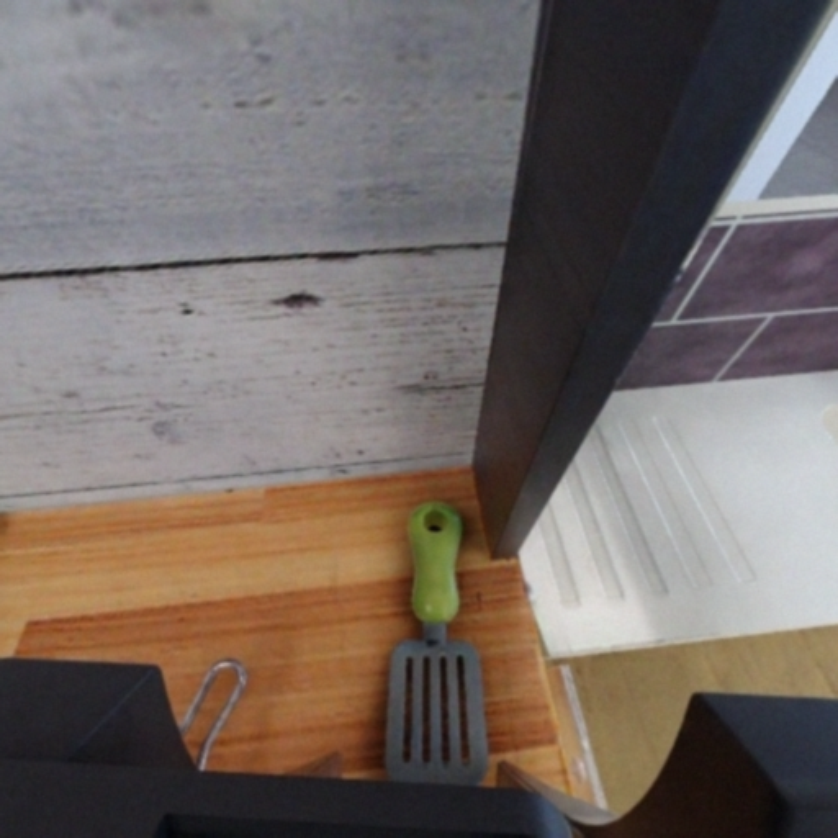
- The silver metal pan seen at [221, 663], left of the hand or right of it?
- In this image, the silver metal pan seen at [221, 663] sits on the gripper's left.
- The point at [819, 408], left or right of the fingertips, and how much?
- Centering the tool tip on the point at [819, 408] calls for a sideways translation of 8.2 inches right.
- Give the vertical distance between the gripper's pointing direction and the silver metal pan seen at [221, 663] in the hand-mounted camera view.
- To bring the jaws onto the silver metal pan seen at [221, 663] vertically in the wrist view, the gripper should travel 0.9 inches up.
